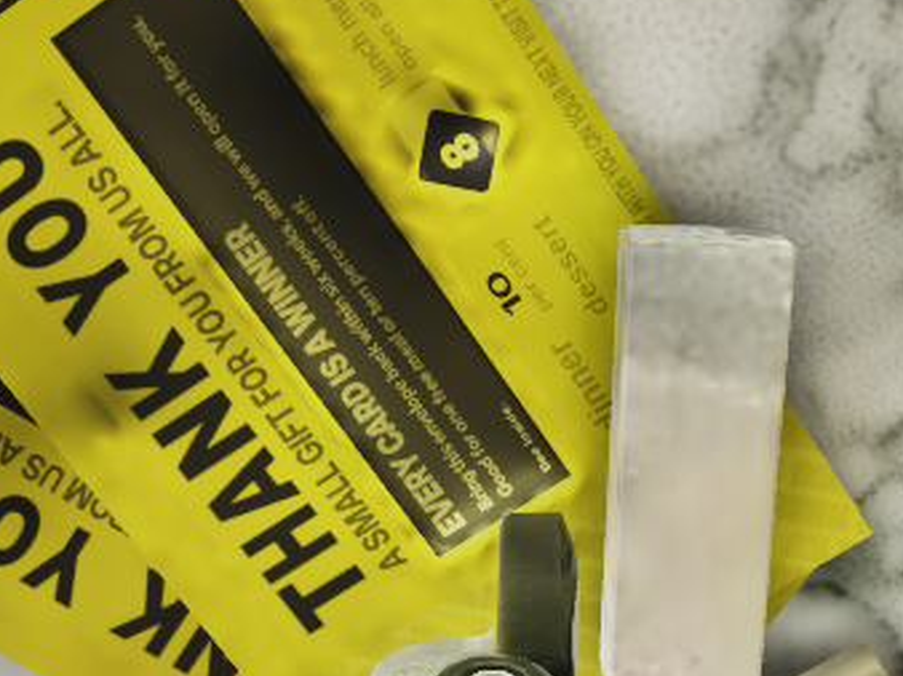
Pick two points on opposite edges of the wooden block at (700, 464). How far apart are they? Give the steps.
True span ≈ 2.6 cm
Edge pixels: (609, 461), (777, 468)
Span in pixels = √((777 − 609)² + (468 − 461)²) = 168 px
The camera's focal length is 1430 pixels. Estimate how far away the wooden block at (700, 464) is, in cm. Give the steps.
Distance = focal length × true span / span in pixels = 1430 × 2.6 / 168 = 22.1 cm
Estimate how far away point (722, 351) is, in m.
0.213
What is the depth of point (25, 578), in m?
0.241
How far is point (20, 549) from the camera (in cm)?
24.0
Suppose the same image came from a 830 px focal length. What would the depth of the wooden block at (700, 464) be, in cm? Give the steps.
Distance = focal length × true span / span in pixels = 830 × 2.6 / 168 = 12.8 cm
